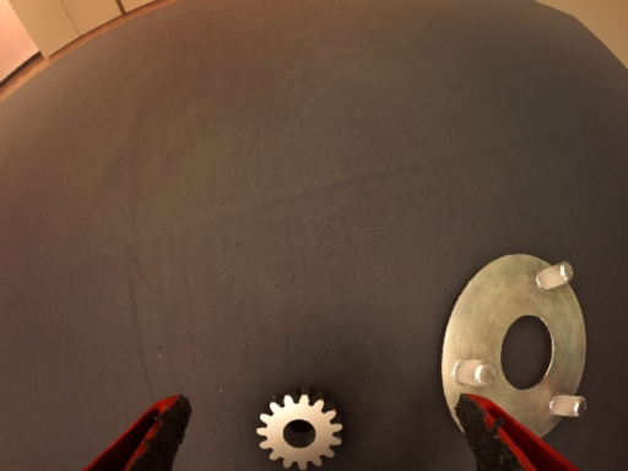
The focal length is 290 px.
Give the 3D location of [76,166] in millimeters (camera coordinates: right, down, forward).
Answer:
(-228, -67, 203)

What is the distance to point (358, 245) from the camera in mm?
176

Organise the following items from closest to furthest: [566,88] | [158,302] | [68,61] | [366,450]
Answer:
[366,450] < [158,302] < [566,88] < [68,61]

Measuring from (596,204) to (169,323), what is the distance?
1.290 feet

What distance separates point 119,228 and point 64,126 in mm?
194

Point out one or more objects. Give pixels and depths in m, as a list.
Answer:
- silver gear (324, 440): 0.113 m
- silver carrier plate (472, 325): 0.149 m

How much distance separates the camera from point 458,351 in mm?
144

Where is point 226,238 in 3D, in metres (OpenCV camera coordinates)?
(-0.056, 0.002, 0.177)

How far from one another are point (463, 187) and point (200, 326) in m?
0.20

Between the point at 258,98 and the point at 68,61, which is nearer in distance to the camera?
the point at 258,98

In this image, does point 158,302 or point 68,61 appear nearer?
point 158,302

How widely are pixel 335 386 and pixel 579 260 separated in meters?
0.23

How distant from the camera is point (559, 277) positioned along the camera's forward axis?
136 mm

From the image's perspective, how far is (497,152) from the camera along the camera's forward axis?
0.677ft

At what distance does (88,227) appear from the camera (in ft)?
0.59

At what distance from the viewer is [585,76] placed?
290 millimetres

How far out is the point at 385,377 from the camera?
0.483 ft

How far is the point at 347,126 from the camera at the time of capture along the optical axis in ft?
0.69
